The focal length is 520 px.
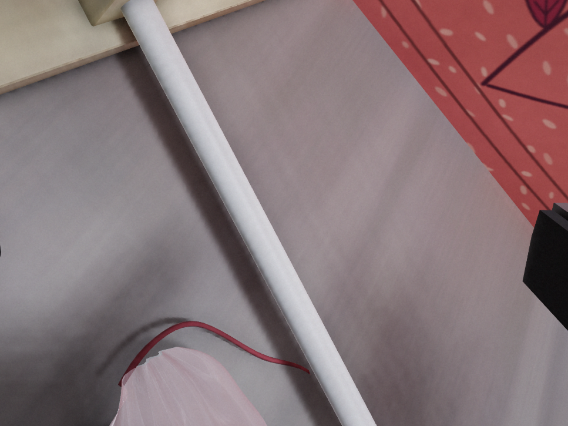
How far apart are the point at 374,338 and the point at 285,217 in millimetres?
77

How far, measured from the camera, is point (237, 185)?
0.620ft

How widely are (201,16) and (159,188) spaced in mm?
76

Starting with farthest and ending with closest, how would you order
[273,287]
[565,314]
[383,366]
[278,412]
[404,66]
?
[404,66], [383,366], [278,412], [273,287], [565,314]

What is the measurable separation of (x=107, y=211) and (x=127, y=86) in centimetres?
5.2

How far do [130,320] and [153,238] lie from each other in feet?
0.10

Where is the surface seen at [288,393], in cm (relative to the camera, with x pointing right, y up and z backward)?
(0.2, -7.7, -22.6)

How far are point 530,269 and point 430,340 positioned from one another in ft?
0.71

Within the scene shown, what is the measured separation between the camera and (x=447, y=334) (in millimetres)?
294

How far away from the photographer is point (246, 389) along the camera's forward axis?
0.21m

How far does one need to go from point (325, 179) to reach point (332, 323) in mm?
69

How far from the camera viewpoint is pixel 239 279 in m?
0.22

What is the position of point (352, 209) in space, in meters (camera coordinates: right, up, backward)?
(0.035, 0.002, -0.267)

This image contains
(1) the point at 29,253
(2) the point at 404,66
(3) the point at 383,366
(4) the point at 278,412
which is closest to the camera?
(1) the point at 29,253

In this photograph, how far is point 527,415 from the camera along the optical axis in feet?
1.06

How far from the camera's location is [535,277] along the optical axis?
80mm

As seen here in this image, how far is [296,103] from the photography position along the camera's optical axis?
0.26 m

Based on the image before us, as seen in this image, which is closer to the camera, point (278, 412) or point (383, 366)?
point (278, 412)

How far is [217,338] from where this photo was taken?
0.691 ft

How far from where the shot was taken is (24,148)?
0.582ft

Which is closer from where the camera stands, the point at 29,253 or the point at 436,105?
the point at 29,253

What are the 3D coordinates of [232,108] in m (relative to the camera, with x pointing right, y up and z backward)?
(-0.023, 0.047, -0.233)

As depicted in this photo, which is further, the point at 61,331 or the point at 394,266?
the point at 394,266
